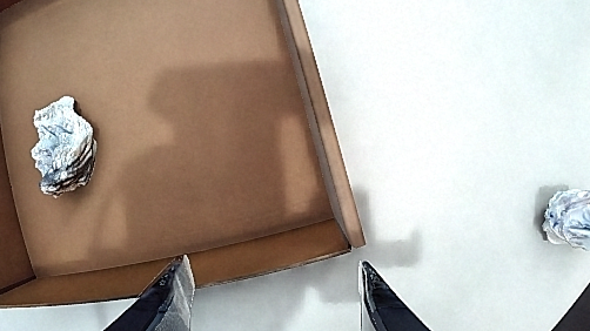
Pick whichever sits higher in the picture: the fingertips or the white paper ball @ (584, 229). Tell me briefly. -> The white paper ball @ (584, 229) is higher in the picture.
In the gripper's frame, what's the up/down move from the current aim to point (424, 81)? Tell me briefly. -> That's 2.6 cm up, gripper frame.
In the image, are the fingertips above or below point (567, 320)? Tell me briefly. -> The fingertips appear above point (567, 320) in the image.
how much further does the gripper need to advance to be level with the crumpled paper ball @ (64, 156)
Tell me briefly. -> 6.9 cm ahead.
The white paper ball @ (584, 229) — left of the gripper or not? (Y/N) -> N
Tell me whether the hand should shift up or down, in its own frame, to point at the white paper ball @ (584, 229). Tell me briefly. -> Shift down.
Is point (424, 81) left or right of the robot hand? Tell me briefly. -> Point (424, 81)? right.
